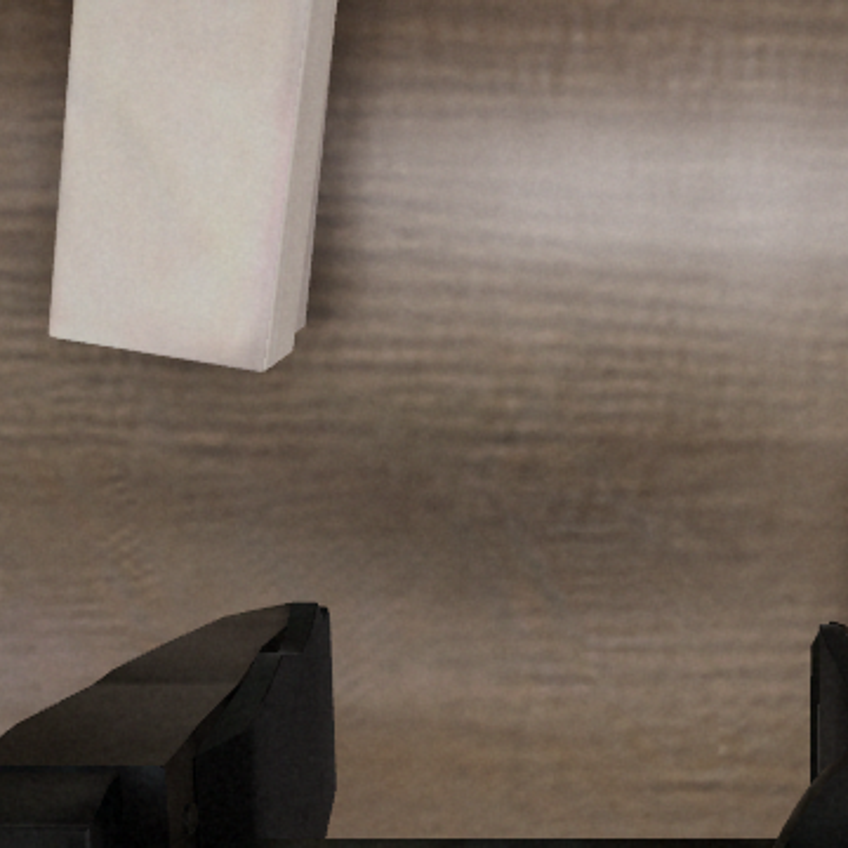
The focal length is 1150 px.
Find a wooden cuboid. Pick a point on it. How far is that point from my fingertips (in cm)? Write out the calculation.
Where the fingertips would meet: at (569, 714), depth ≈ 12.9 cm
Wooden cuboid: at (184, 232), depth ≈ 14.5 cm
Forward = object depth - fingertip depth = 14.5 - 12.9 = 1.6 cm
Right of the fingertips ≈ -4.9 cm
Down from the fingertips ≈ -5.7 cm
Distance = sqrt(forward^2 + right^2 + down^2) = sqrt(1.6^2 + (-4.9)^2 + (-5.7)^2) = 7.7 cm
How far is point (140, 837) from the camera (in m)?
0.082
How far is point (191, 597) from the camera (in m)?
0.190
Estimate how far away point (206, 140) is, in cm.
14.3
